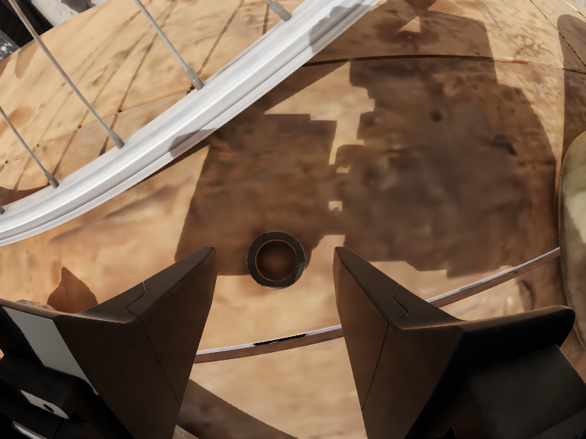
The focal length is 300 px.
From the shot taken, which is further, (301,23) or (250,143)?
(250,143)

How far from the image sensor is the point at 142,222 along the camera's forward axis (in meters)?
0.139

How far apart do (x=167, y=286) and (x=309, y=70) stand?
141 millimetres

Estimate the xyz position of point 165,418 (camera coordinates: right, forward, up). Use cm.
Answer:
(-3.4, 6.2, -5.3)

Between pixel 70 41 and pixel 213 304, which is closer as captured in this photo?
pixel 213 304

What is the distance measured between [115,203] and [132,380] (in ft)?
0.384

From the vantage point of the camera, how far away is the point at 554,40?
0.177 m

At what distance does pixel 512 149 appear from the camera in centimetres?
15.0

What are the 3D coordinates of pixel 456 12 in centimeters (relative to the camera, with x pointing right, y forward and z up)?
(13.1, 17.4, 16.6)

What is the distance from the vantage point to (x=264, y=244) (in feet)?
0.444

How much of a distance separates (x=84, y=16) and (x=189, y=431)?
0.321 m

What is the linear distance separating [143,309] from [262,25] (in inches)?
7.11

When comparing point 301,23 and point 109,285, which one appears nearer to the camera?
point 301,23

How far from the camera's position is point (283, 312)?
132mm

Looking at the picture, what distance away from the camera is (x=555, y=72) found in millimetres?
167

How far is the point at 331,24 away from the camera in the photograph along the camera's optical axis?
0.324 ft

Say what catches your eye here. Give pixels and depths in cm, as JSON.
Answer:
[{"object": "silver bicycle wheel", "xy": [311, 20], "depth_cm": 9.7}, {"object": "small black ring", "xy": [255, 246], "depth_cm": 13.1}]

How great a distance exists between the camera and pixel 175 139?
119 millimetres
